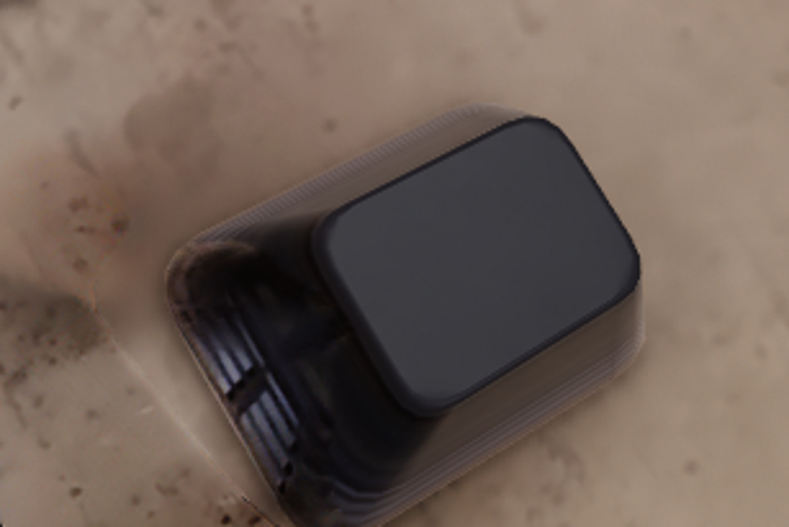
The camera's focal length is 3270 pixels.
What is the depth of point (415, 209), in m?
2.460
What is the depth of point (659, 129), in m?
2.714
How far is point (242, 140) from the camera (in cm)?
269.5
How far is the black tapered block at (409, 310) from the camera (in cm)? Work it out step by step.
Actual span ≈ 35.9 cm
Edge pixels: (226, 416), (606, 197)
Span in the image = sqrt((606 - 226)^2 + (416 - 197)^2) = 439 px
Depth = focal length * actual span / span in the image = 3270 * 35.9 / 439 = 267.4 cm
